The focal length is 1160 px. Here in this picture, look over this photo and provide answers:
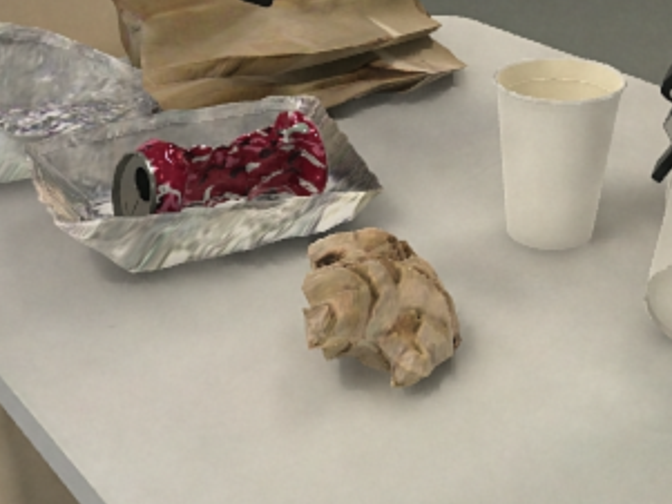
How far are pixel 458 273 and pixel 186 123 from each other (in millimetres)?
238

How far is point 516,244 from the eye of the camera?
2.379 ft

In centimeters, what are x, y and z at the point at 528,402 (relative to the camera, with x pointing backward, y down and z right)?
(-57.4, 7.6, 9.7)

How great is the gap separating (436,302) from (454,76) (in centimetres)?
44.6

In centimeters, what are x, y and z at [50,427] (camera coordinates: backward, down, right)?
(-57.1, 8.6, -14.0)

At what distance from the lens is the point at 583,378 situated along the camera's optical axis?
0.59 m

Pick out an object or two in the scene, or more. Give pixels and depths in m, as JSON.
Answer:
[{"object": "red can", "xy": [179, 172], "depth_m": 0.706}, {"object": "crumpled brown paper", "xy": [351, 313], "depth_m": 0.569}]

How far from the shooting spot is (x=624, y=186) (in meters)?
0.80

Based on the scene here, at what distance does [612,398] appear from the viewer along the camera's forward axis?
1.885ft

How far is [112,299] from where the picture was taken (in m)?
0.68

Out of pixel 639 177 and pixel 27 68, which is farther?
pixel 27 68

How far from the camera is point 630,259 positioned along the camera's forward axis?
2.303ft

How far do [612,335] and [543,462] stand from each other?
122 millimetres

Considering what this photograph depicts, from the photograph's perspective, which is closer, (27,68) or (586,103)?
(586,103)

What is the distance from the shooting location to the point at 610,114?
2.225 ft

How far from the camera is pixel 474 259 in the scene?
2.325 ft

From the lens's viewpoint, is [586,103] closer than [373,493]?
No

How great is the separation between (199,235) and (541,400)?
0.24 m
